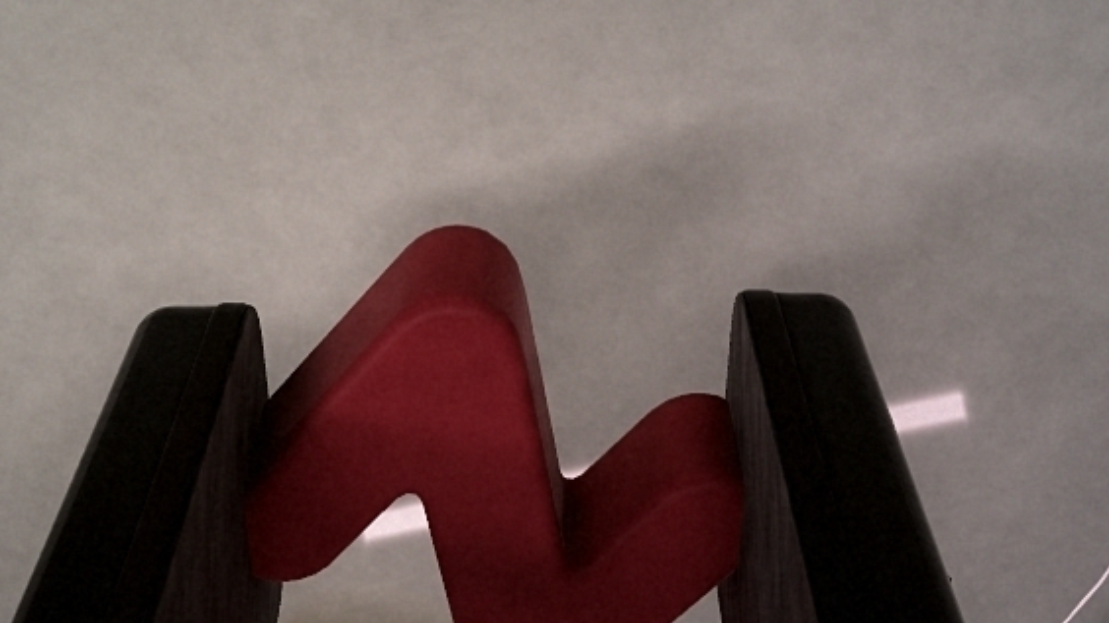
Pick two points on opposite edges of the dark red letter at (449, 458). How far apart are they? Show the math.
Physical size ~ 2.6 cm
Edge pixels: (306, 357), (676, 618)
Apparent size = sqrt((676 - 306)**2 + (618 - 357)**2) = 453 px
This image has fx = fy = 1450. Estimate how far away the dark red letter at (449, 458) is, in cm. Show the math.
Distance = focal length * physical size / apparent size = 1450 * 2.6 / 453 = 8.3 cm
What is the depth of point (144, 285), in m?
0.12
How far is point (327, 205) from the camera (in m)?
0.12
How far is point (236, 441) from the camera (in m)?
0.08
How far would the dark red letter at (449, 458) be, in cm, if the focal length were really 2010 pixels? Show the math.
Distance = focal length * physical size / apparent size = 2010 * 2.6 / 453 = 11.5 cm
